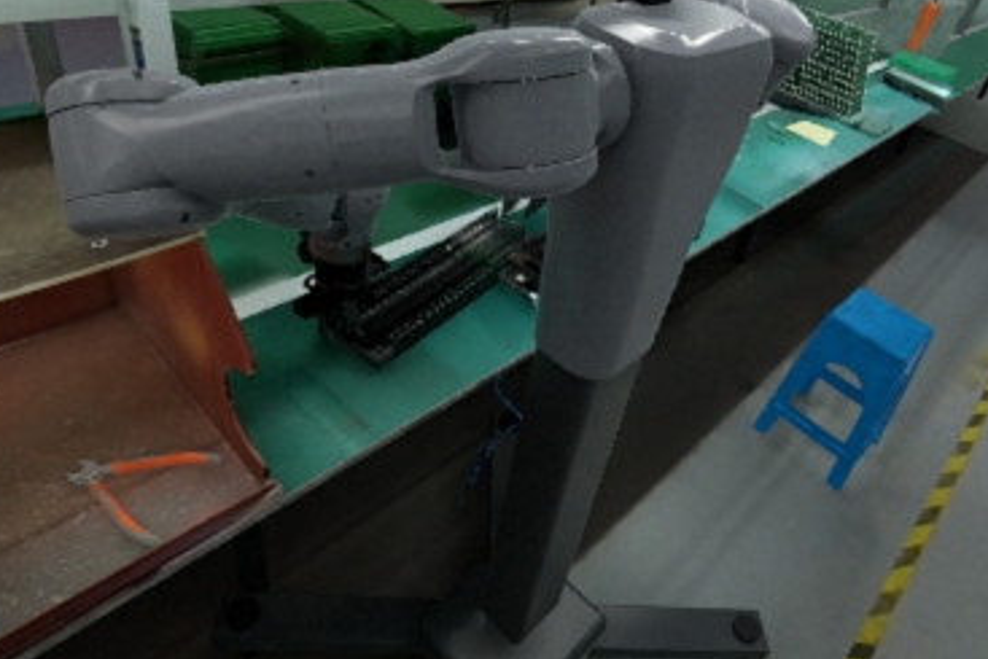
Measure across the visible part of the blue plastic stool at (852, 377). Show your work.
Real span ≈ 42.8 cm
Opposite edges: (812, 437), (899, 308)
Apparent span = √((899 - 812)² + (437 - 308)²) = 156 px
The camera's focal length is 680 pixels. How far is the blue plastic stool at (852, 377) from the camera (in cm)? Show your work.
Depth = focal length × real span / apparent span = 680 × 42.8 / 156 = 186.6 cm
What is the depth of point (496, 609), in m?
1.19
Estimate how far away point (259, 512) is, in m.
0.76
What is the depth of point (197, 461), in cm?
77.7
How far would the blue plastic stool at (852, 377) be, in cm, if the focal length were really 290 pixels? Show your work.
Depth = focal length × real span / apparent span = 290 × 42.8 / 156 = 79.6 cm
